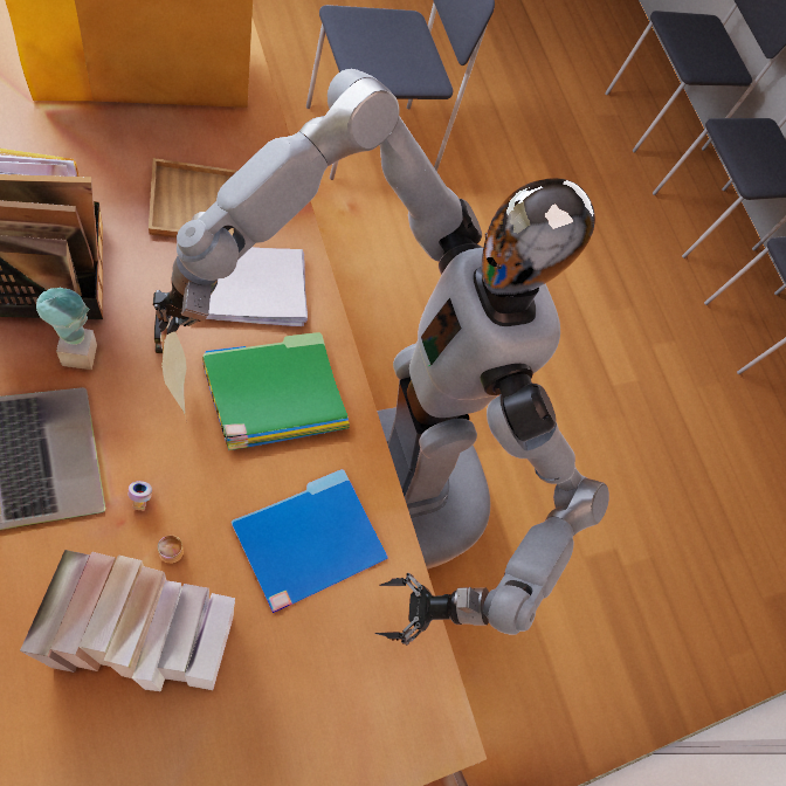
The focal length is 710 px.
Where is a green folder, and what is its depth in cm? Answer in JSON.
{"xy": [276, 383], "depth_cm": 178.3}
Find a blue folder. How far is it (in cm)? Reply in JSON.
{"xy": [309, 539], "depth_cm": 168.7}
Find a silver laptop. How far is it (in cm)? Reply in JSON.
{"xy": [59, 464], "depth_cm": 156.6}
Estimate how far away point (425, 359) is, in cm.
151.8
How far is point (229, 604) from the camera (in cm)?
137.4
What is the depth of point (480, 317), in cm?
134.6
